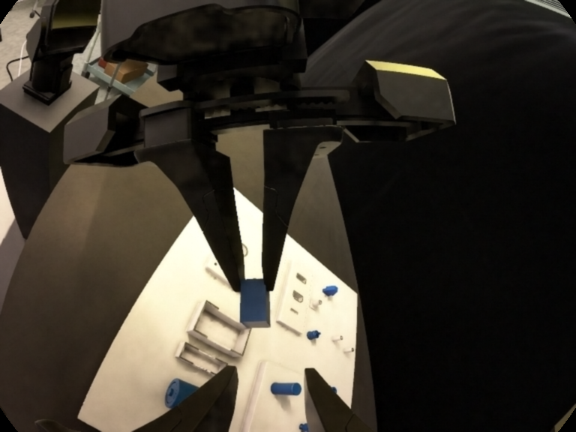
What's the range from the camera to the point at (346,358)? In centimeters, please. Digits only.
37.6
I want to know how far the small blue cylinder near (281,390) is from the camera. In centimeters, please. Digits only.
22.4
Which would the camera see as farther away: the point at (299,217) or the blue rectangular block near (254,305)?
point at (299,217)
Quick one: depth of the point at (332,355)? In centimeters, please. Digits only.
35.6
